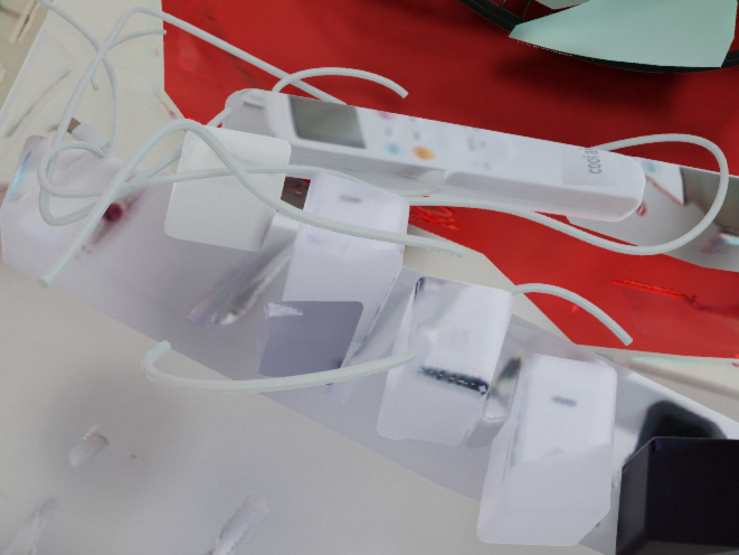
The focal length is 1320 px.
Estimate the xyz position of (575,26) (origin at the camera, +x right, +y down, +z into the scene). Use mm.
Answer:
(88, -107, 566)

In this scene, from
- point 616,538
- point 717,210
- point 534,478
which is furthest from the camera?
point 717,210

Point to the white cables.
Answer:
(688, 139)

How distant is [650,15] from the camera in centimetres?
56.7

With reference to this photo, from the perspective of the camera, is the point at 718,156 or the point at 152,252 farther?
the point at 718,156

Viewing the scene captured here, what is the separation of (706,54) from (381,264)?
190 millimetres

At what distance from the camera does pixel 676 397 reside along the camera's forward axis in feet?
1.726

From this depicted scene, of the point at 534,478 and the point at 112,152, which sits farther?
the point at 112,152

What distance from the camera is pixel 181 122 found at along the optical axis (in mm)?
415

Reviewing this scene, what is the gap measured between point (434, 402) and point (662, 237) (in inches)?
6.38

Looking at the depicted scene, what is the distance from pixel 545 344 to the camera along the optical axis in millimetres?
520

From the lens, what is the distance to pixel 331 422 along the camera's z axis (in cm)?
50.2

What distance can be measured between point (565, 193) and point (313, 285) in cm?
11.9

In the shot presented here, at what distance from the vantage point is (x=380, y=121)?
53.9cm

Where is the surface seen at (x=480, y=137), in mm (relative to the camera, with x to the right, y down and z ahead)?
(45, -57, 542)

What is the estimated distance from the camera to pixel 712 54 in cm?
55.1

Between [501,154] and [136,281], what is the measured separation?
0.156m

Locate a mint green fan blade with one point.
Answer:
(699, 6)

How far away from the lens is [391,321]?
50.7 cm
